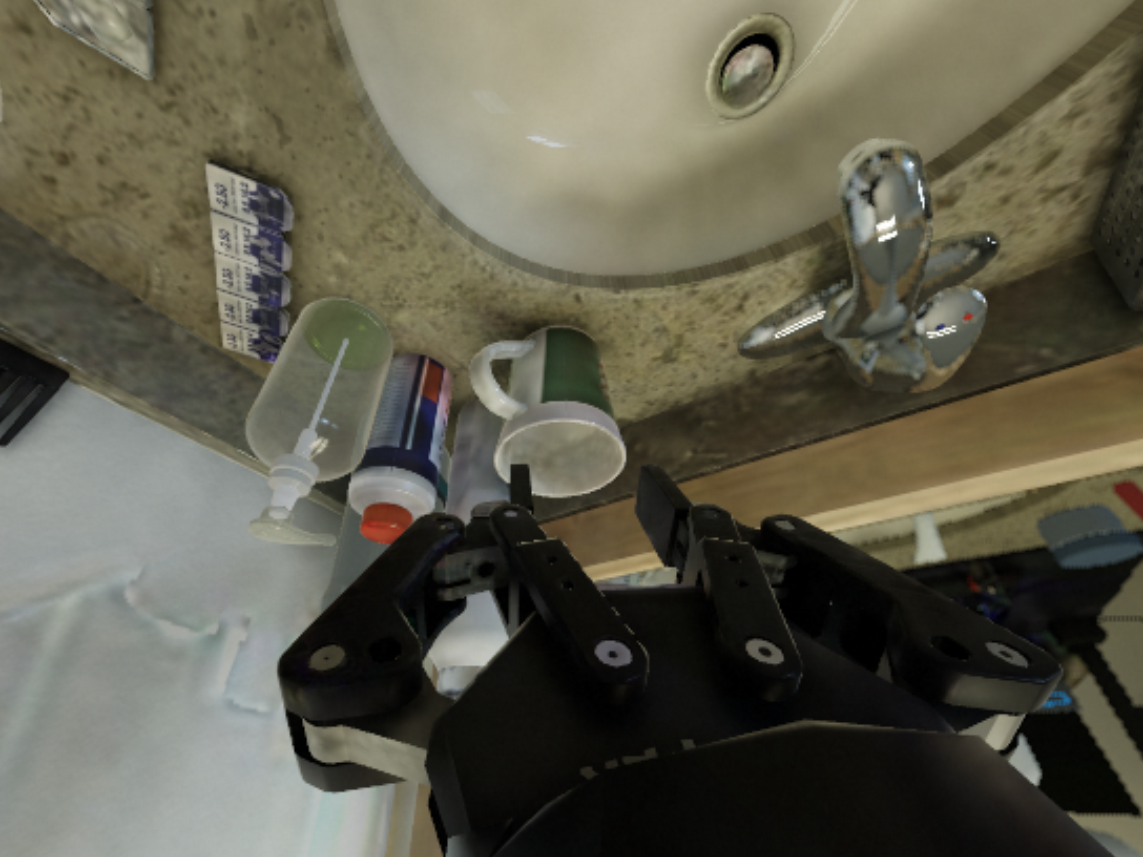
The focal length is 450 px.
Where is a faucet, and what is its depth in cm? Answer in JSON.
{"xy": [902, 219], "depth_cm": 20.7}
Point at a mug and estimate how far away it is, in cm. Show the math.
Pixel: (562, 454)
Endpoints: (527, 336), (572, 495)
Size in pixels = sqrt((572 - 527)**2 + (495 - 336)**2) = 165 px
Physical size ~ 12.6 cm
Depth = focal length * physical size / size in pixels = 450 * 12.6 / 165 = 34.4 cm
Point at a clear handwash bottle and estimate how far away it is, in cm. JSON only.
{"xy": [328, 393], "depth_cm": 27.8}
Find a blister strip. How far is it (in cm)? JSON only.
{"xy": [253, 307], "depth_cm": 32.7}
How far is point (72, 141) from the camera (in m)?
0.255
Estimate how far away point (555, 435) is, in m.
0.373
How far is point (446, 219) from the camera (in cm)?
29.0
